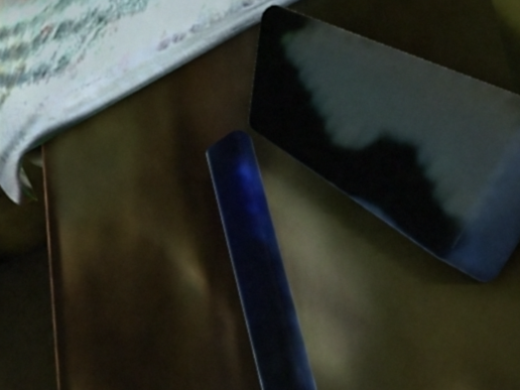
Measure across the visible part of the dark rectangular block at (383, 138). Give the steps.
Actual span ~ 6.2 cm
Edge pixels: (347, 195), (432, 62)
Span in pixels = sqrt((432 - 347)**2 + (195 - 62)**2) = 158 px
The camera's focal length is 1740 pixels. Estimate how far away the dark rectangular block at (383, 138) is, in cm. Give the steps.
Depth = focal length * actual span / span in pixels = 1740 * 6.2 / 158 = 68.3 cm
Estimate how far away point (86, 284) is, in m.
0.817
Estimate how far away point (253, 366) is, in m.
0.734
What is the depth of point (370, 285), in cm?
71.0
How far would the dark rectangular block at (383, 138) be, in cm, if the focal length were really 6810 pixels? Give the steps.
Depth = focal length * actual span / span in pixels = 6810 * 6.2 / 158 = 267.2 cm
